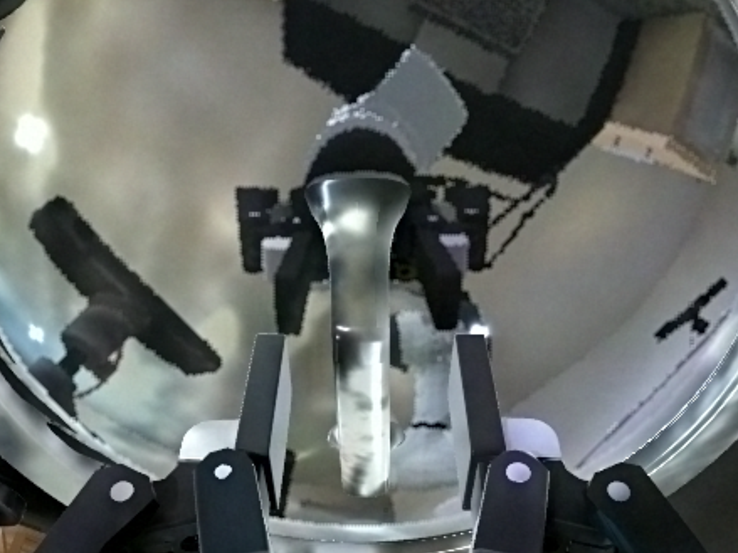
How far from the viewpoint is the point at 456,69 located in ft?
0.43

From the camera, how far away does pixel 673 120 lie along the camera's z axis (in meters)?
0.14

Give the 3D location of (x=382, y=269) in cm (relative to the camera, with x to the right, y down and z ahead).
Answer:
(0.3, -0.1, 13.1)

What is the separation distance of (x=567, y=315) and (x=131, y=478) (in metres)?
0.12

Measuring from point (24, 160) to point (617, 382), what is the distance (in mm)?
184

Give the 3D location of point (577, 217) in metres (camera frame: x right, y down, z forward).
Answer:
(0.051, -0.015, 0.149)

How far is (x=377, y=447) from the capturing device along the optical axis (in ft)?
0.46

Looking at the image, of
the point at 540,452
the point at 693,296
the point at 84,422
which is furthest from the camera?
the point at 84,422

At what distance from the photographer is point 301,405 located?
7.06 inches

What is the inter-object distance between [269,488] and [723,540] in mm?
298

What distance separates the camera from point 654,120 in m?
0.14

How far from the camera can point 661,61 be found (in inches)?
5.19

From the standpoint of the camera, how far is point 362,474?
14.6cm

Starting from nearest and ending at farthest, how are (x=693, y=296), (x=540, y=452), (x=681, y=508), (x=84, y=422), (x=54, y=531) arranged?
(x=54, y=531) < (x=540, y=452) < (x=693, y=296) < (x=84, y=422) < (x=681, y=508)

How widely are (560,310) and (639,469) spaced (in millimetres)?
62

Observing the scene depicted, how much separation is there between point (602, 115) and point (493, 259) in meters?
0.04

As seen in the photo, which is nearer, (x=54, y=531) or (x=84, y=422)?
(x=54, y=531)

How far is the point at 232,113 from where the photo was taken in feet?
0.44

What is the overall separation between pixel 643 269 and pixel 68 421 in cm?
19.5

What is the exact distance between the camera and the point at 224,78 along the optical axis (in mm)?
130

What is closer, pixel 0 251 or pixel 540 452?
pixel 540 452

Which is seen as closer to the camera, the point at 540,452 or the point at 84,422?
the point at 540,452

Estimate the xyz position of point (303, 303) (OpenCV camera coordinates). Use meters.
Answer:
(-0.016, 0.007, 0.157)
